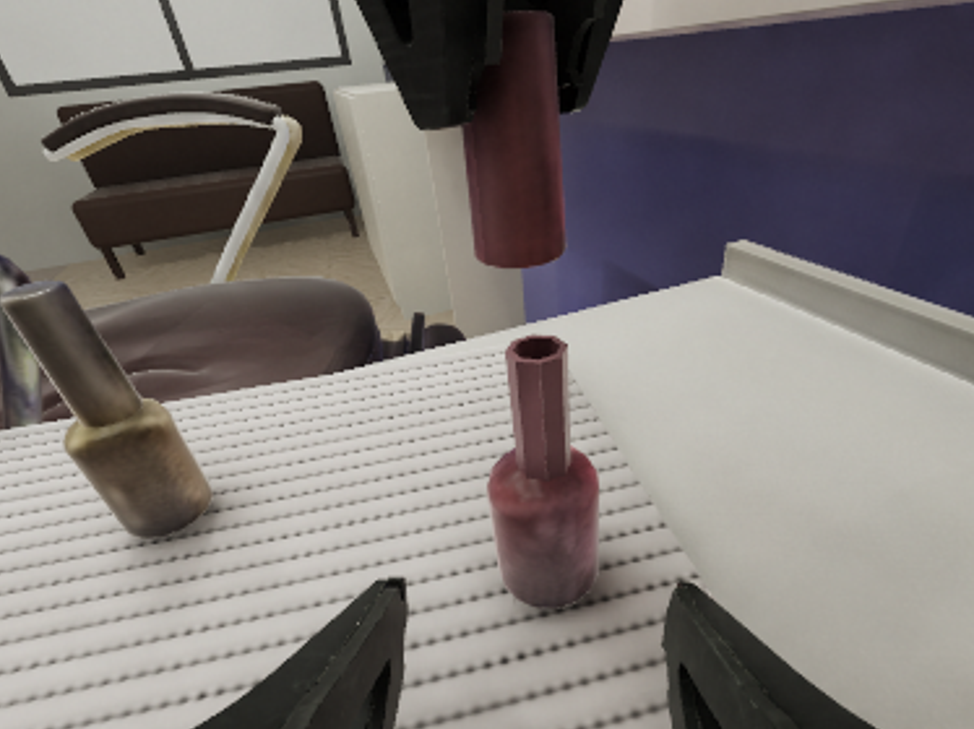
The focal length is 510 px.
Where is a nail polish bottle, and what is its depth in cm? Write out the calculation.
Pixel: (118, 469)
Edge pixels: (113, 424), (177, 531)
Apparent size = sqrt((177 - 113)^2 + (531 - 424)^2) = 125 px
Real size ≈ 3.9 cm
Depth = focal length * real size / apparent size = 510 * 3.9 / 125 = 15.9 cm
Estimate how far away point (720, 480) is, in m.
0.170
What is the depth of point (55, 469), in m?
0.197
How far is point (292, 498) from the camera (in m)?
0.173
